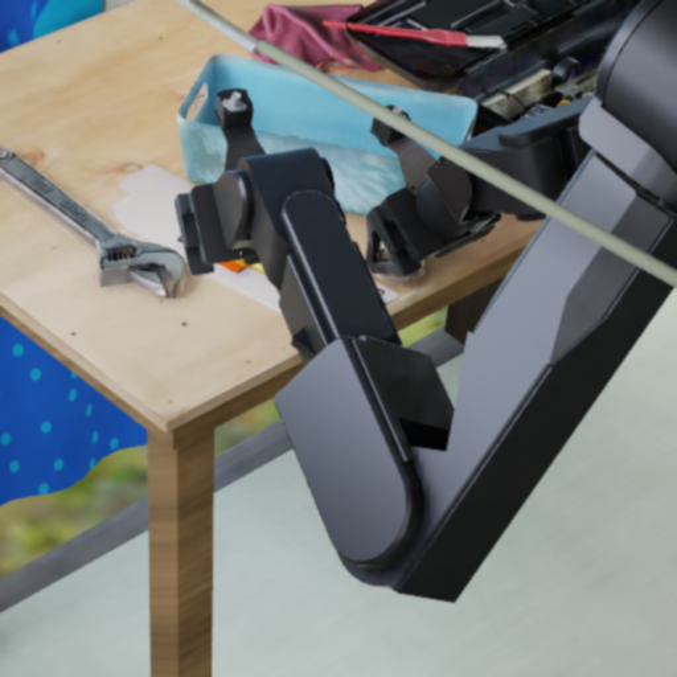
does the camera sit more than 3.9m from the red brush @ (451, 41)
No.

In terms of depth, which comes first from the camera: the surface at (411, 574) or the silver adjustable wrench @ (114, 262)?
The surface at (411, 574).

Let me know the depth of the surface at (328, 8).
2.54m.

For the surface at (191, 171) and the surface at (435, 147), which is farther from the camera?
The surface at (191, 171).

